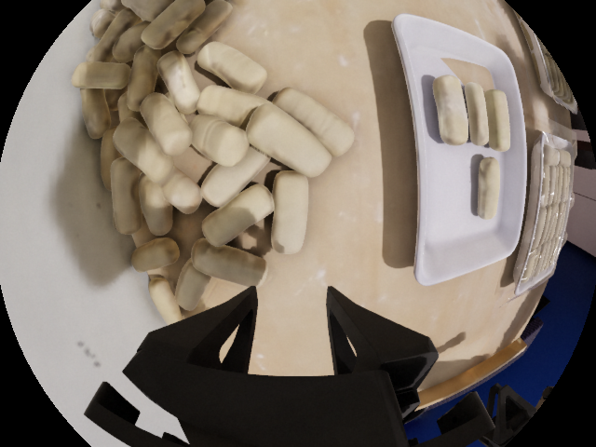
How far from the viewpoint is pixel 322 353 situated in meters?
0.235

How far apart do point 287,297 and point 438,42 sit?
0.969 feet

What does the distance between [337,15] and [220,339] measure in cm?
23.7

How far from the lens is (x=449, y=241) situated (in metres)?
0.177

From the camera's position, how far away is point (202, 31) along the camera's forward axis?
0.348ft

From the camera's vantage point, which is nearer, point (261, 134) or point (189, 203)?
point (261, 134)

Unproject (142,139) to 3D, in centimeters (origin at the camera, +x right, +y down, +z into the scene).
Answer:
(-11.3, -6.1, 11.4)

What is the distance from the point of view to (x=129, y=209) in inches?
5.23

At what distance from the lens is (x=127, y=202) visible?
12.9 cm

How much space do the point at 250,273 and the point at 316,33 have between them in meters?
0.214

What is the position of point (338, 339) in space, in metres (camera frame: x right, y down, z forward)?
(0.021, 0.060, 0.095)

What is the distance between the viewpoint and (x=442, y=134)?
136 millimetres

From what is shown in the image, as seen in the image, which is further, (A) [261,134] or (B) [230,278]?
(B) [230,278]

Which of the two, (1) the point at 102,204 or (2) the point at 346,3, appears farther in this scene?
(1) the point at 102,204

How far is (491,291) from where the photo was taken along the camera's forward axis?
213 mm

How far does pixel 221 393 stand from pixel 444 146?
0.723ft

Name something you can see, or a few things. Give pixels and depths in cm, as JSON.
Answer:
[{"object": "food packaging", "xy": [531, 267], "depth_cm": 16.0}, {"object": "dough roll", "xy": [295, 205], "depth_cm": 15.0}]

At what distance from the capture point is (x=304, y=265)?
0.192 m
